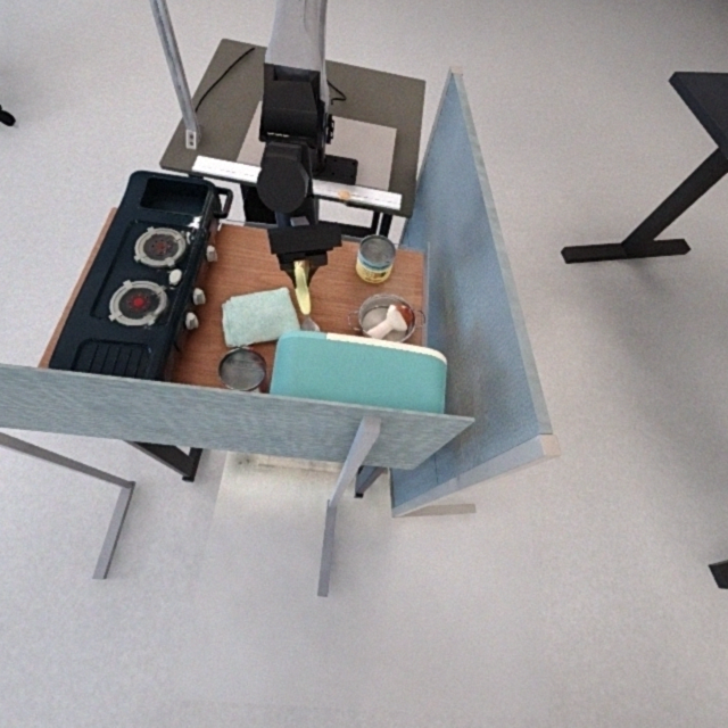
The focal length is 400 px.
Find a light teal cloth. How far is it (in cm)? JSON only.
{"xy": [248, 324], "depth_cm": 67.1}
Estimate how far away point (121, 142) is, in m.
1.785
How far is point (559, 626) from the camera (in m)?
1.193
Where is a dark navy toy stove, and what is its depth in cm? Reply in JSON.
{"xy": [163, 256], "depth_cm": 66.6}
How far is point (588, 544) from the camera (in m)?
1.303
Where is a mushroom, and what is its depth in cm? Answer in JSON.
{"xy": [397, 321], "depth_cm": 67.4}
